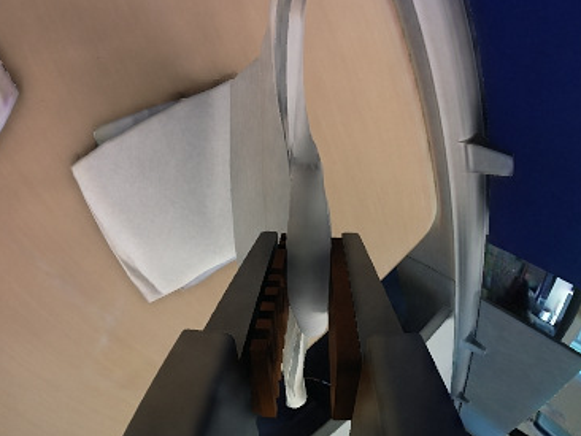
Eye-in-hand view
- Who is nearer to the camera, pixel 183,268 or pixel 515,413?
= pixel 183,268
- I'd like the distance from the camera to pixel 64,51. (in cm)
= 15.7
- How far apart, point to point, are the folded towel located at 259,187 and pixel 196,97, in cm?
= 11.5
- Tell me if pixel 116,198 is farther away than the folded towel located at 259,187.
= yes
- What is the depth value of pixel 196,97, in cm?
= 21.0
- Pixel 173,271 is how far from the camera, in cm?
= 25.1
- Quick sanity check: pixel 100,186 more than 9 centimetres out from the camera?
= yes
